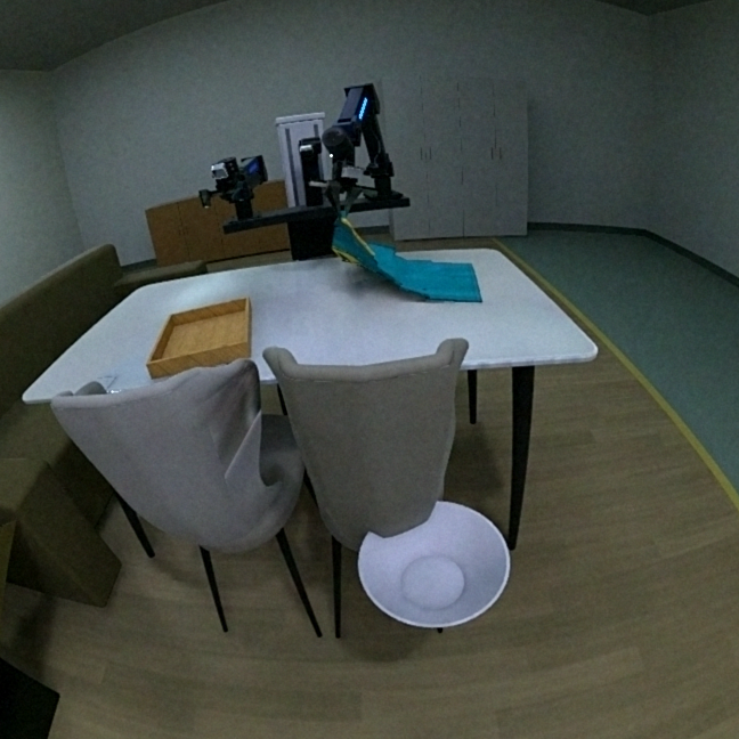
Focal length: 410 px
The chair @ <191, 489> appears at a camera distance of 60.2 centimetres.
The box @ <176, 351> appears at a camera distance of 88.9 centimetres.
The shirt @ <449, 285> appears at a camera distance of 109.1 centimetres.
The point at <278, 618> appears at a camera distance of 103.3 centimetres.
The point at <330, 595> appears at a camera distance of 110.0 centimetres.
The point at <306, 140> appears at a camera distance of 115.9 centimetres.
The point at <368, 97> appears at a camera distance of 103.1 centimetres.
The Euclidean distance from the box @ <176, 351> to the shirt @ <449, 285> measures 72.8 centimetres.
